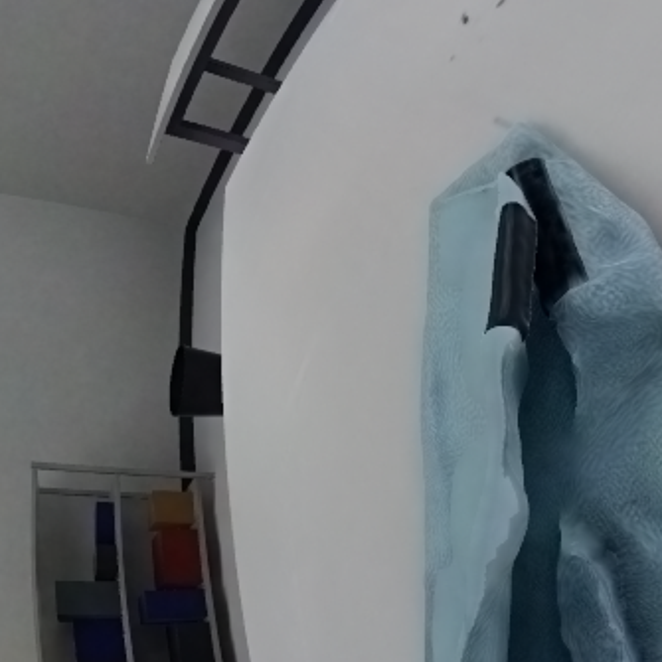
How far is the light blue cloth at (524, 643) from me, looking through this camera?
14.6 cm

how far between the spot at pixel (249, 165) and the light blue cloth at (524, 643)
50.6 cm

What's the depth to the spot at pixel (396, 498)?
23.0 cm

In the actual world, the spot at pixel (641, 558) is how far from the spot at pixel (392, 68)?
30.0 cm

Distance from the spot at pixel (425, 589) to the spot at pixel (578, 194)?
15.5 cm

Tell me how far into the scene the spot at pixel (425, 589) sits, measured from the camera.
19.3 cm

